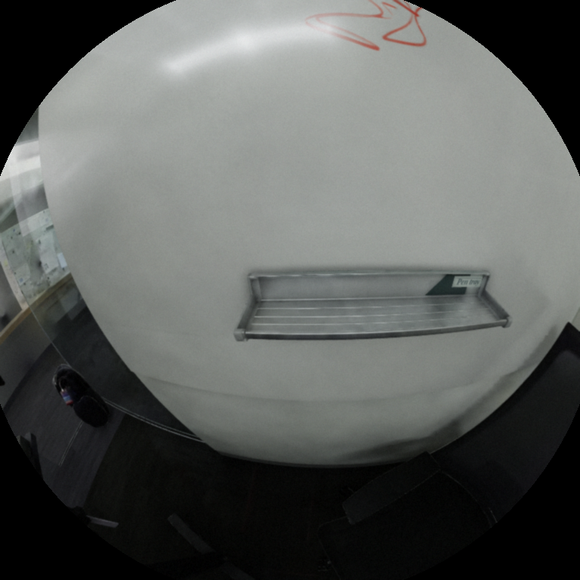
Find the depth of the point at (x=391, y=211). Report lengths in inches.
around 7.1 inches
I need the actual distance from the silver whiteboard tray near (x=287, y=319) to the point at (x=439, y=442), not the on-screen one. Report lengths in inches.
around 38.5 inches
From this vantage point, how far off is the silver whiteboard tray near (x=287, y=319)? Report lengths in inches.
around 8.4 inches
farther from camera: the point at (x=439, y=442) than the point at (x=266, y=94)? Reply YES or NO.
YES
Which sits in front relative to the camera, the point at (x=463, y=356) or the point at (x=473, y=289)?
the point at (x=473, y=289)
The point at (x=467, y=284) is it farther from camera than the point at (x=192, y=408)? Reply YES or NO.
NO
